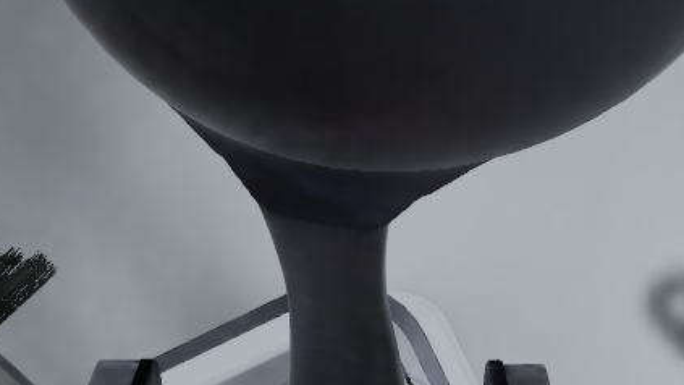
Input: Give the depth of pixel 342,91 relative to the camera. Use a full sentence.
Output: Pixel 342,91 is at a depth of 4.5 in.
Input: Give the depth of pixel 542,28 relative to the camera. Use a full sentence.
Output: Pixel 542,28 is at a depth of 4.2 in.
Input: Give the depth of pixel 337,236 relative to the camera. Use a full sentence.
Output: Pixel 337,236 is at a depth of 5.7 in.
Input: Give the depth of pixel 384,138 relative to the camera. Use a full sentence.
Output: Pixel 384,138 is at a depth of 4.8 in.
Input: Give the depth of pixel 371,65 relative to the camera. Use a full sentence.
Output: Pixel 371,65 is at a depth of 4.3 in.
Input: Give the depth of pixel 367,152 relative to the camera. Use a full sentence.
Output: Pixel 367,152 is at a depth of 4.9 in.
